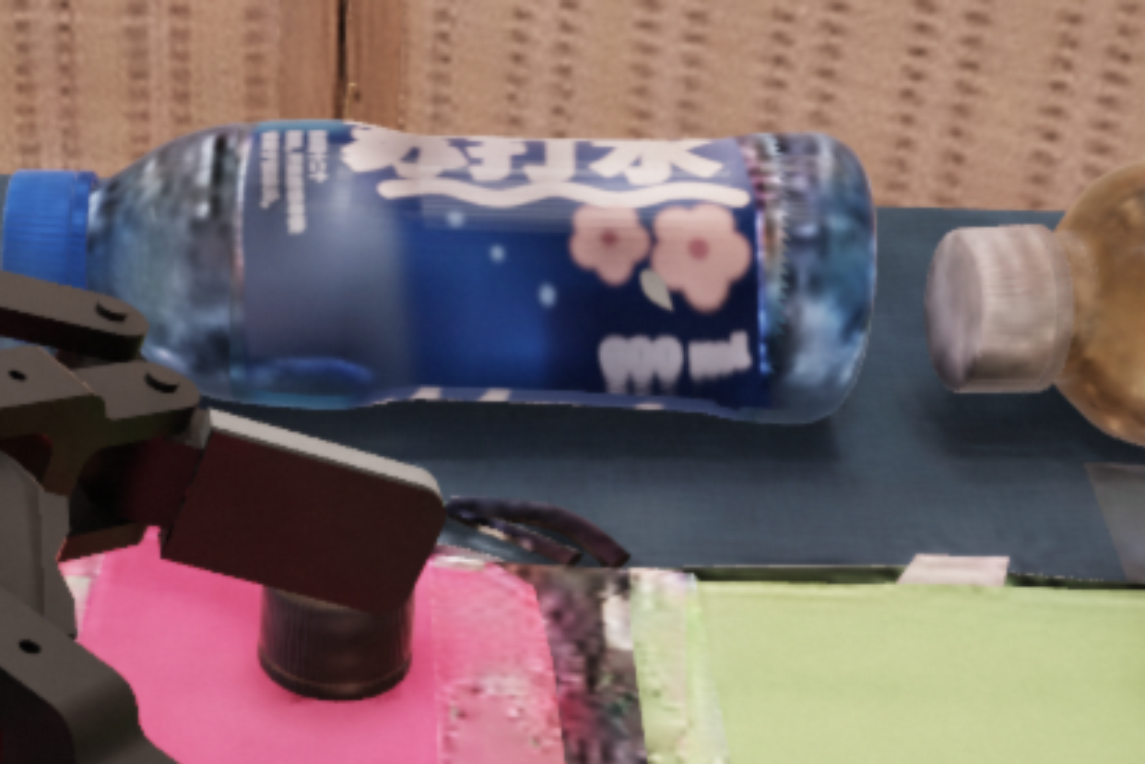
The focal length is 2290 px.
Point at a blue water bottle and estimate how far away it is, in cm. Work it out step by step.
Location: (236, 211)
Edge pixels: (86, 258), (876, 280)
Size in the image = sqrt((876 - 86)^2 + (280 - 258)^2) = 790 px
Real size ≈ 18.5 cm
Depth = focal length * real size / size in the image = 2290 * 18.5 / 790 = 53.6 cm
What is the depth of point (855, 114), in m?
1.084
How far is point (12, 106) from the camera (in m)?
1.178
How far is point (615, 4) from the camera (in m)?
1.076
